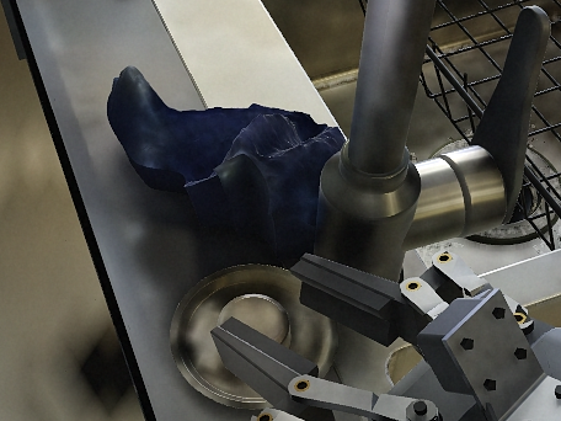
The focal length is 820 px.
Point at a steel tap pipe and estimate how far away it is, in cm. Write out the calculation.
Position in the image: (394, 85)
Edges: (358, 76), (418, 84)
Span in pixels = √((418 - 358)² + (84 - 76)²) = 61 px
Physical span ≈ 2.2 cm
Depth = focal length × physical span / span in pixels = 820 × 2.2 / 61 = 29.6 cm
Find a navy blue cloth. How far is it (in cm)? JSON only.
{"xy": [265, 171], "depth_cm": 37.3}
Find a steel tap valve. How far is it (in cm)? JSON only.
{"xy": [497, 156], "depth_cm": 37.1}
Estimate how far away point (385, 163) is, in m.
0.334
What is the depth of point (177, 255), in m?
0.436
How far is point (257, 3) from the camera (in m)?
0.551
